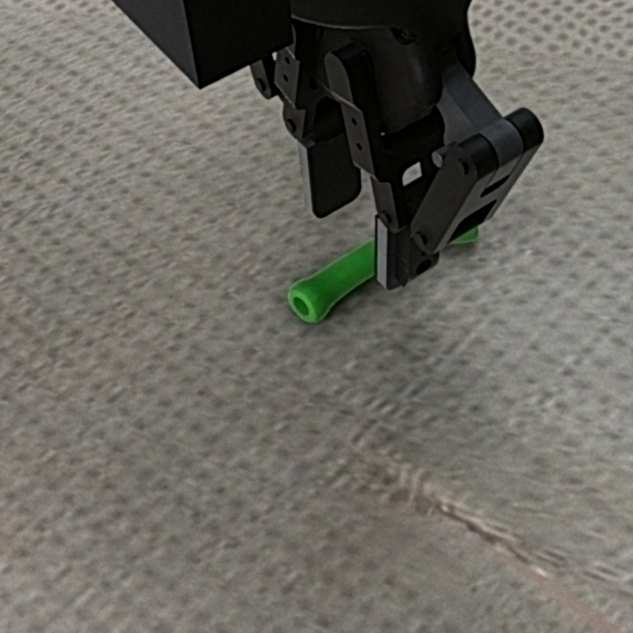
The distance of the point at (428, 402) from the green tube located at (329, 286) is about 6 centimetres.
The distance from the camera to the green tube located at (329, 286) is 39 centimetres.
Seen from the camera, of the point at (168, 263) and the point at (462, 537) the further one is the point at (168, 263).
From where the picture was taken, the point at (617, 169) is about 44 centimetres away.
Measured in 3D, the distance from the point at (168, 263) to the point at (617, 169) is 19 centimetres.
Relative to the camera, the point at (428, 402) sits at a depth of 37 centimetres.
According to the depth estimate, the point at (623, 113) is 45 centimetres from the camera.
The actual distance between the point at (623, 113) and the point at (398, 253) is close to 15 centimetres.
